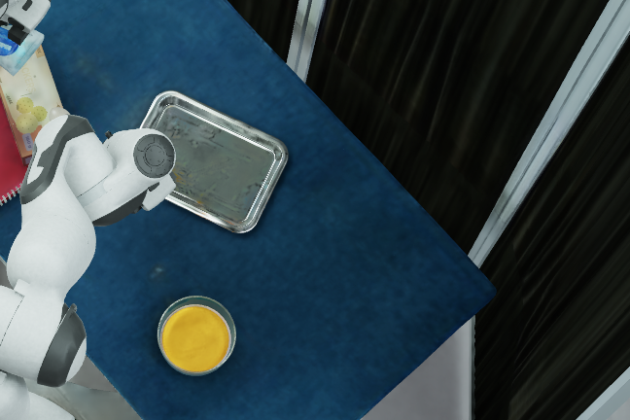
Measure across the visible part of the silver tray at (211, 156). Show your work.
Physical span ≈ 18.3 cm
Edge pixels: (183, 207), (227, 114)
Span in the image = sqrt((227 - 183)^2 + (207 - 114)^2) = 103 px
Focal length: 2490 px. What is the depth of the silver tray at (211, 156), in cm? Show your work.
Distance = focal length * physical span / span in the image = 2490 * 18.3 / 103 = 442.4 cm
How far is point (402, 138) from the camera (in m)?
4.615
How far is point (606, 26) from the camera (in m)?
3.543
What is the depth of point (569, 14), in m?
3.633
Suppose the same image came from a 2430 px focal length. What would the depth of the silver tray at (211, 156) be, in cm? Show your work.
Distance = focal length * physical span / span in the image = 2430 * 18.3 / 103 = 431.7 cm
